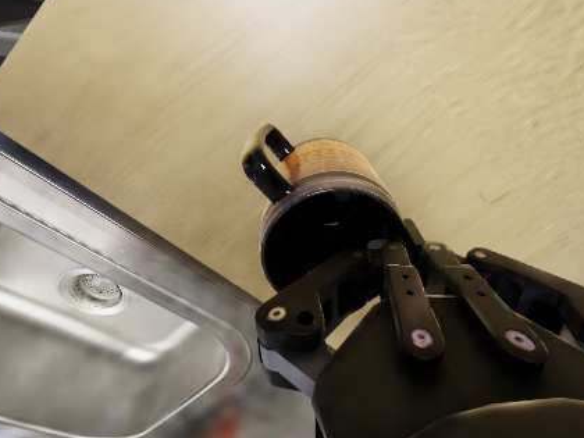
Q1. Tell me how far into the scene the surface at (362, 277) sits, measured from the camera.
A) 0.114 m
B) 0.065 m
A1. A

Q2. Camera-wise, the sink strainer located at (110, 294) or the surface at (505, 157), which is closer?
A) the sink strainer located at (110, 294)
B) the surface at (505, 157)
A2. B

Q3. Distance from camera to the surface at (398, 67) minus distance to the surface at (269, 216): what is it?
A) 0.151 m
B) 0.062 m
C) 0.097 m
A3. B

Q4. Seen from the camera, which is farther off, the surface at (540, 348) or the surface at (378, 310)?
A) the surface at (540, 348)
B) the surface at (378, 310)
A4. B

